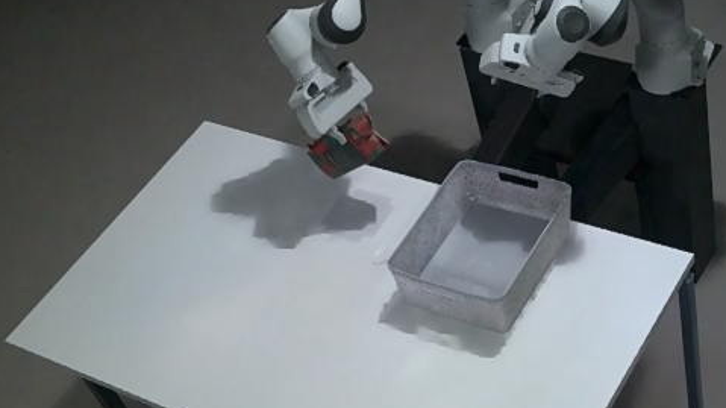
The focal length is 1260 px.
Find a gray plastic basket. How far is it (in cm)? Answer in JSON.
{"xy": [490, 267], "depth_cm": 272.6}
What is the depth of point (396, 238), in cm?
284.6
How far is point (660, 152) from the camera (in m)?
3.234
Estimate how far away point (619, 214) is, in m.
3.801
